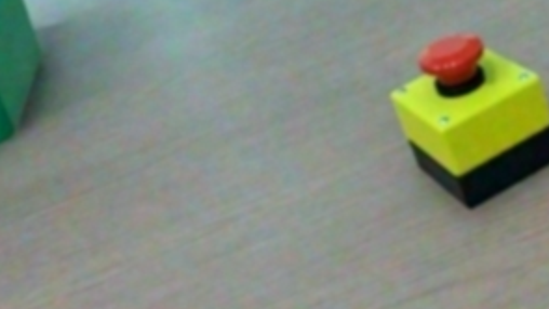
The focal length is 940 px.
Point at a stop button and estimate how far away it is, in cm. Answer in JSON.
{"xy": [458, 101], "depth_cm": 54.6}
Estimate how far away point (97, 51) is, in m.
1.064
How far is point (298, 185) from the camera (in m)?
0.647
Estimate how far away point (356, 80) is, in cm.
75.3
